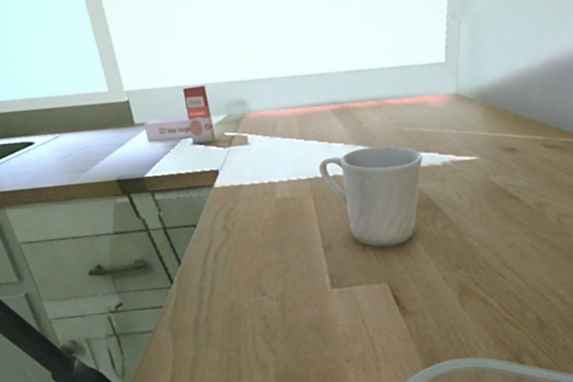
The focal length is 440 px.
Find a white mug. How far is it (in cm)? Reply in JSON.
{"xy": [384, 174], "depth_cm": 41.5}
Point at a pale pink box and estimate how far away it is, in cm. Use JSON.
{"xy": [156, 127], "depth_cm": 104.0}
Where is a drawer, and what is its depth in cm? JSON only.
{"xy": [127, 262], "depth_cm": 84.8}
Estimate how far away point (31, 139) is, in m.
1.19
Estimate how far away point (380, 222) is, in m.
0.44
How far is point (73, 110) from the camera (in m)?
1.29
